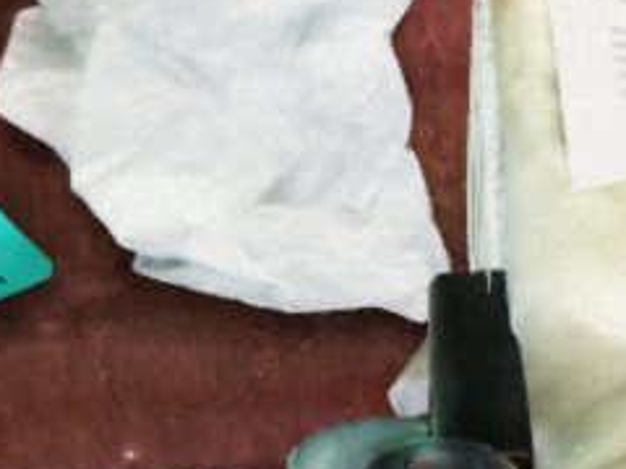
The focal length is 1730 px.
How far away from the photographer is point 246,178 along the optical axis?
0.494 m

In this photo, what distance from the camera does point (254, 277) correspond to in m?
0.507

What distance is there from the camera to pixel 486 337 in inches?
5.90

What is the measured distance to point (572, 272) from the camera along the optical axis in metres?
0.150

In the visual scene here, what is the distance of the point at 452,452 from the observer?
126mm

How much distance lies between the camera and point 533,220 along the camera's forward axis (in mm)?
157

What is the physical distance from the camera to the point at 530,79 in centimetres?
17.6

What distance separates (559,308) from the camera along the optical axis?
0.148m

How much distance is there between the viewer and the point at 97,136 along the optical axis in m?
0.484
